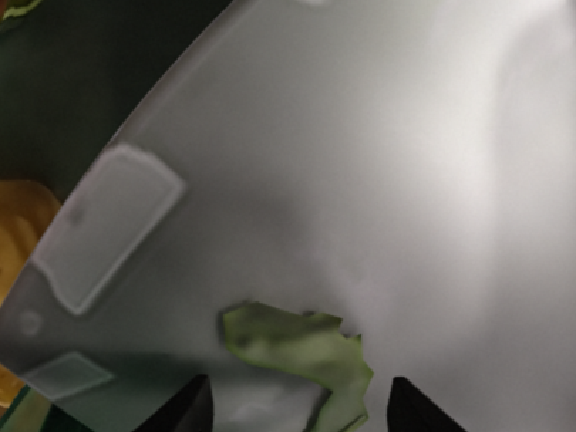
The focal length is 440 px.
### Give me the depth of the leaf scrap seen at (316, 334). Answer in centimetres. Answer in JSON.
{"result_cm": 11.2}

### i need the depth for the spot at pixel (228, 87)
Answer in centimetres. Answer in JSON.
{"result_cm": 9.1}

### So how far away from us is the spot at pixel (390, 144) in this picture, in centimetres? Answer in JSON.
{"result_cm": 9.6}

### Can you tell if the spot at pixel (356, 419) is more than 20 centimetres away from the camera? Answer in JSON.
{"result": false}

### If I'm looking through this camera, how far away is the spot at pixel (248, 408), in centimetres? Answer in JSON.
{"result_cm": 12.8}

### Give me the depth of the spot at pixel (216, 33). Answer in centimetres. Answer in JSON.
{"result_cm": 8.6}

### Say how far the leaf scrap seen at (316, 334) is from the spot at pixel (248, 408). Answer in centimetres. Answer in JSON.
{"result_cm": 3.9}

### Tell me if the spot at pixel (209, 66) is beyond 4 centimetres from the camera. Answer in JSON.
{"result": true}

